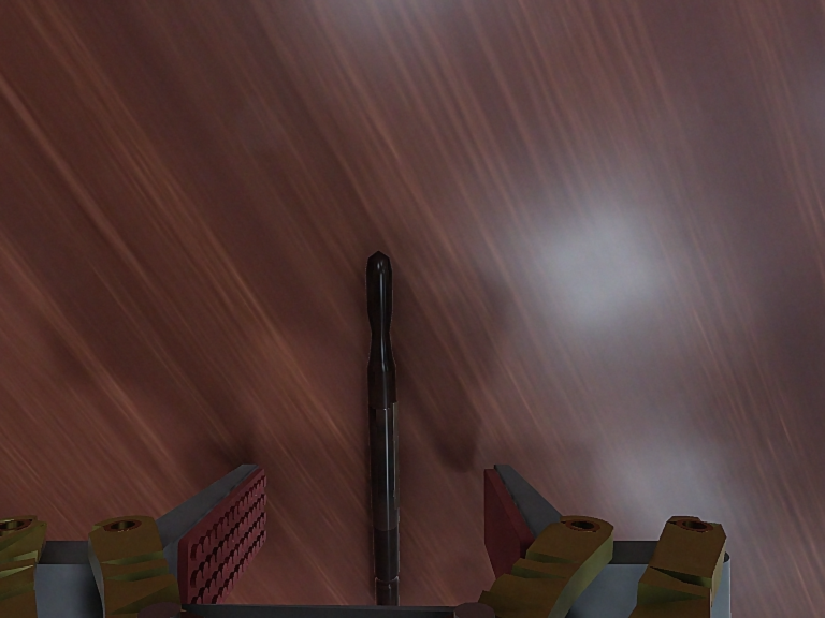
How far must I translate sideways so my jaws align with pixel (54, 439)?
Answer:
Seen from the wrist camera, pixel (54, 439) is offset from the fingertips by 10.5 cm to the left.
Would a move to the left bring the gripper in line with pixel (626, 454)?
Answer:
no
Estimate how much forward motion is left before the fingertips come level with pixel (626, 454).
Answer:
Depth-wise, along the approach, pixel (626, 454) lies in front of the fingers by 1.8 cm.
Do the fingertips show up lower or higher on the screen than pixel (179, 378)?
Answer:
The fingertips are lower in the frame.
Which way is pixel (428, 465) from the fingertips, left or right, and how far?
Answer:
Laterally, pixel (428, 465) lies away from the gripper tips by 1.6 cm to the right.
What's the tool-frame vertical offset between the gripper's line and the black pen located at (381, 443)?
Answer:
In the gripper frame, the vertical correction needed to align with the black pen located at (381, 443) is 1.6 cm up.
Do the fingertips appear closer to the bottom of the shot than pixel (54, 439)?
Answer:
Yes.
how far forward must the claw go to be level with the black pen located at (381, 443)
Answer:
Counting only the direction the gripper points, the black pen located at (381, 443) is ahead of the jaw tips by 0.6 cm.
